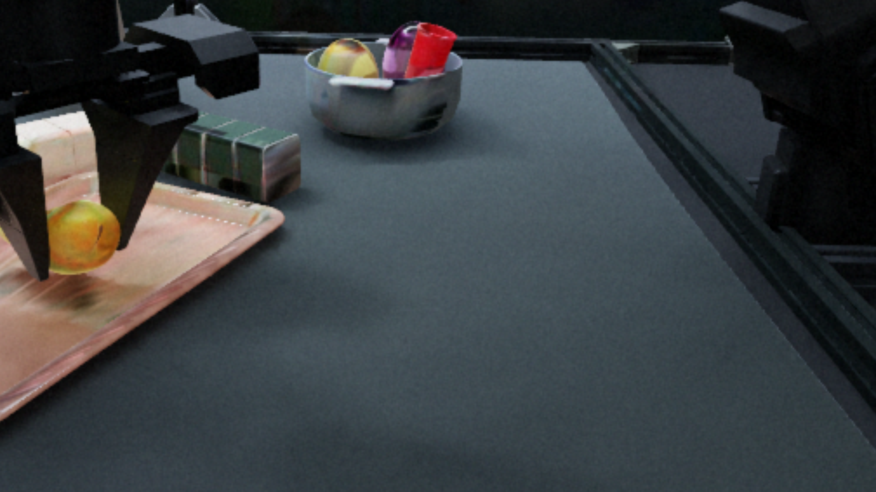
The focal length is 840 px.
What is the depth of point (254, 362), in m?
0.356
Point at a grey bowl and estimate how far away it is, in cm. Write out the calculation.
Location: (419, 108)
Endpoints: (306, 89), (460, 89)
Size in pixels = 460 - 306 = 154 px
Real size ~ 11.3 cm
Depth = focal length * real size / size in pixels = 840 * 11.3 / 154 = 61.6 cm
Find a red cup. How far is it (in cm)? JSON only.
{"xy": [435, 47], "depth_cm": 58.8}
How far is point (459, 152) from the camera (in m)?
0.603
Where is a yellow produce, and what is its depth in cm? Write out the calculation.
Location: (89, 246)
Endpoints: (82, 200), (85, 272)
Size in pixels = sqrt((85 - 82)**2 + (272 - 200)**2) = 72 px
Real size ~ 3.3 cm
Depth = focal length * real size / size in pixels = 840 * 3.3 / 72 = 38.5 cm
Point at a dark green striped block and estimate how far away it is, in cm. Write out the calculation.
Location: (275, 167)
Endpoints: (227, 190), (244, 122)
Size in pixels = sqrt((244 - 227)**2 + (190 - 122)**2) = 70 px
Real size ~ 4.5 cm
Depth = focal length * real size / size in pixels = 840 * 4.5 / 70 = 54.0 cm
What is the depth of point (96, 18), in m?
0.336
